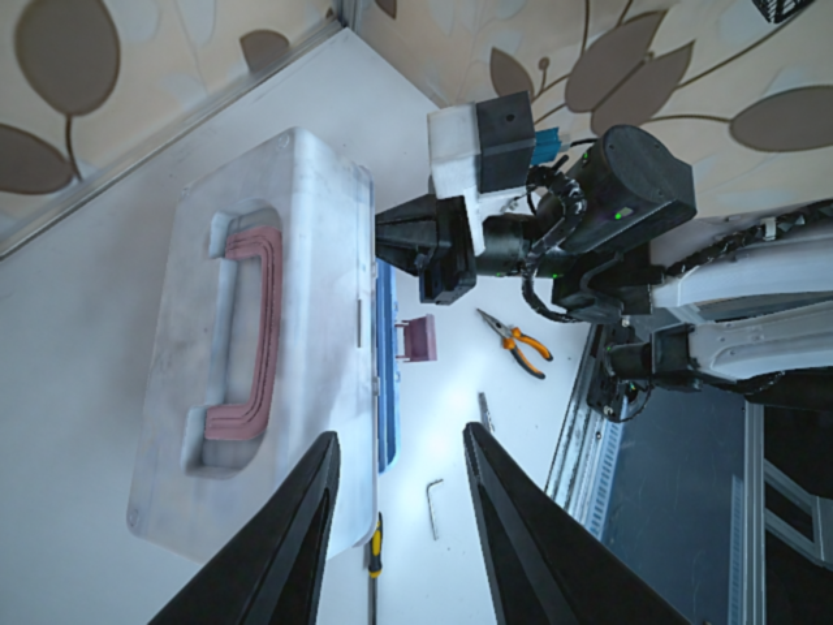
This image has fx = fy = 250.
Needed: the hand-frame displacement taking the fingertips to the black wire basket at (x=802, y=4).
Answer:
331 millimeters to the right / 221 millimeters up / 205 millimeters forward.
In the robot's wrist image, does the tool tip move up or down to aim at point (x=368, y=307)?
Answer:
Up.
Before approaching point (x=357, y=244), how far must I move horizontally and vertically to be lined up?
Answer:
29 millimeters to the left / 53 millimeters up.
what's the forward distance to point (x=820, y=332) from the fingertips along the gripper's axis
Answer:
105 millimeters.
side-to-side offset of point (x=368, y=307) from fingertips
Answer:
22 millimeters to the left.
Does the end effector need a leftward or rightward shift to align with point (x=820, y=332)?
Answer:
Right.
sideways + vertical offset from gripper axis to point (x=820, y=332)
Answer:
373 millimeters to the right / 28 millimeters down.
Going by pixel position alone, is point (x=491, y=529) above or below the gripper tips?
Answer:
Below.
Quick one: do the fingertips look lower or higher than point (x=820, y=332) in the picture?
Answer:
Lower.
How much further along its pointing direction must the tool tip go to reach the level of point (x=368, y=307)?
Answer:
95 millimeters.
